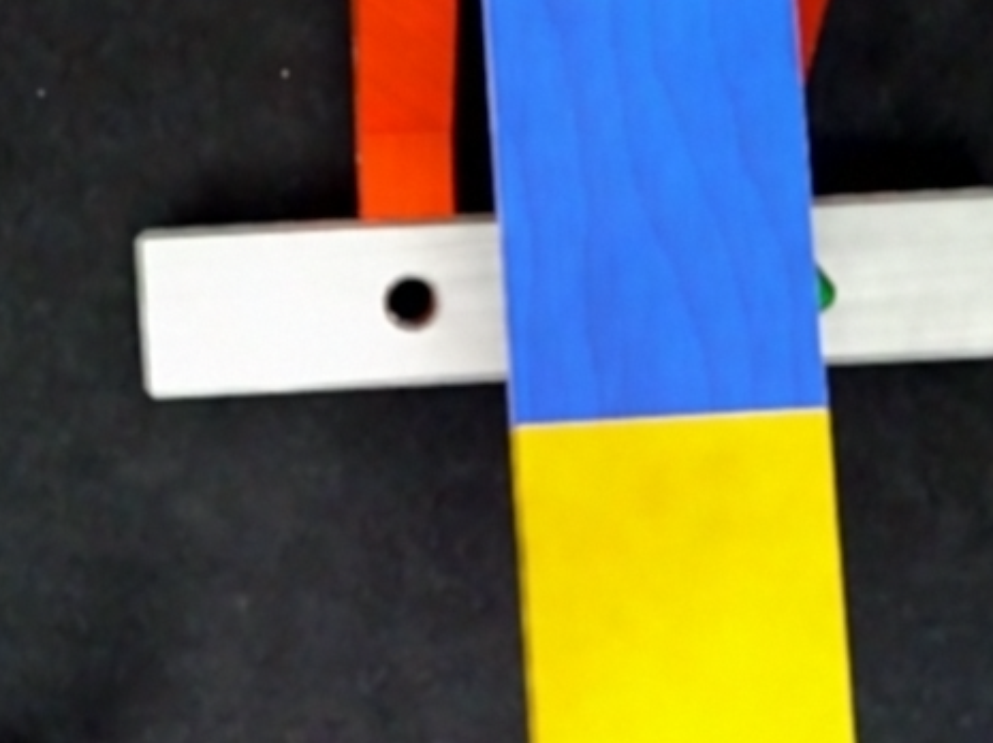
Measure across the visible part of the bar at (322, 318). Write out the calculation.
Real size ≈ 1.8 cm
Edge pixels: (317, 222), (326, 388)
Size in the image = √((326 − 317)² + (388 − 222)²) = 166 px
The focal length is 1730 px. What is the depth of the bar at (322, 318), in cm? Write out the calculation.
Distance = focal length × real size / size in the image = 1730 × 1.8 / 166 = 18.8 cm
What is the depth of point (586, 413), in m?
0.144
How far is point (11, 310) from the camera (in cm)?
19.9
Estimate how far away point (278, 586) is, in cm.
20.5
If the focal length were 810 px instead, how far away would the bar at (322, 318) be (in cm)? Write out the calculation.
Distance = focal length × real size / size in the image = 810 × 1.8 / 166 = 8.8 cm
